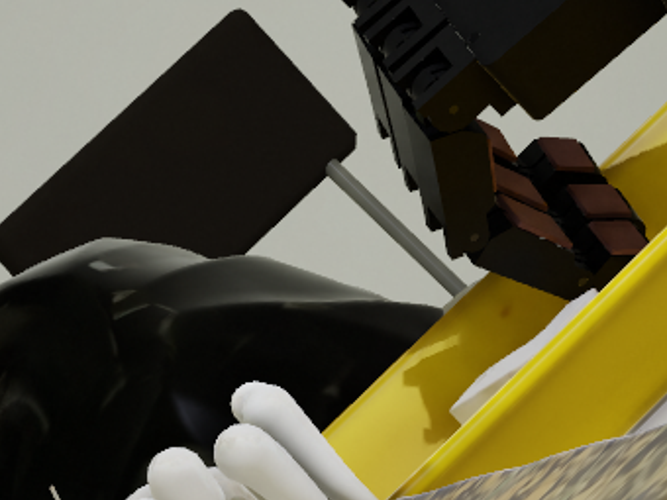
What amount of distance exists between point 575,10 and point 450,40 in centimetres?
5.3

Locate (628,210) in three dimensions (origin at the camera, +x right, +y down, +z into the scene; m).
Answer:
(0.122, -0.016, 1.565)

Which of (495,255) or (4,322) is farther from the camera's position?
(4,322)

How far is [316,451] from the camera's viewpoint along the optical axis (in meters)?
1.23

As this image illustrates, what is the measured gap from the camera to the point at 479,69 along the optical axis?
1455 mm

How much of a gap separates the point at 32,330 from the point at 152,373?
3.25 inches

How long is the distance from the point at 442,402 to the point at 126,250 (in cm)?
33.1

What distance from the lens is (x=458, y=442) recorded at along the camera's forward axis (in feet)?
4.30

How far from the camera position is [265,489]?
4.018 ft

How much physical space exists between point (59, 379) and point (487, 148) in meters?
0.39

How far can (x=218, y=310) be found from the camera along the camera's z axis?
70.96 inches

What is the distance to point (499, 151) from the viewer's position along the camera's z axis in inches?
61.69

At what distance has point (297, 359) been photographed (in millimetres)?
1794

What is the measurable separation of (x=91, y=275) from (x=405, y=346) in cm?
15.7

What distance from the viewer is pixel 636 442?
102.5cm

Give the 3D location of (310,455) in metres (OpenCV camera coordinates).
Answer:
(-0.007, 0.067, 1.234)

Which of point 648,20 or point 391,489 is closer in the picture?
point 648,20

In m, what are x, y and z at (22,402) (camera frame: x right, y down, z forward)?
(-0.149, 0.073, 1.815)

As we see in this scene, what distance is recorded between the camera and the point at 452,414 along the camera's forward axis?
158.9 cm

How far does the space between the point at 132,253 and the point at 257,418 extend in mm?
649

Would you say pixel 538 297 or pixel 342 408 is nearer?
pixel 538 297

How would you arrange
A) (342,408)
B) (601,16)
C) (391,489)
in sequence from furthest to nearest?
1. (342,408)
2. (391,489)
3. (601,16)

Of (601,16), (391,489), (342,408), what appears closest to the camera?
(601,16)
